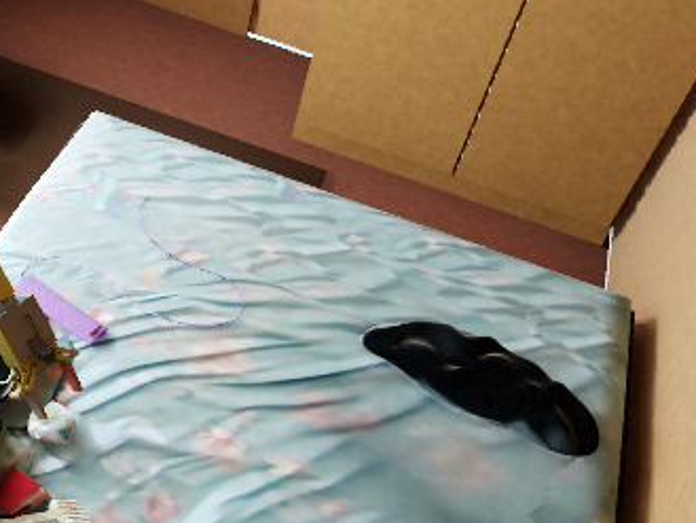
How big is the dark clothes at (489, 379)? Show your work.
Real span: about 50.4 cm
Opposite edges: (374, 327), (598, 429)
Apparent span = sqrt((598 - 374)^2 + (429 - 327)^2) = 246 px
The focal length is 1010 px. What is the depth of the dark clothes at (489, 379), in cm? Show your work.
Distance from the camera = focal length * real span / apparent span = 1010 * 50.4 / 246 = 206.9 cm
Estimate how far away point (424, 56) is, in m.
2.847
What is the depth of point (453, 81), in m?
2.876
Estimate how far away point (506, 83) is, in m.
2.836
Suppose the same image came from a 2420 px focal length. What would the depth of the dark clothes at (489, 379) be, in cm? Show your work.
Distance from the camera = focal length * real span / apparent span = 2420 * 50.4 / 246 = 495.8 cm
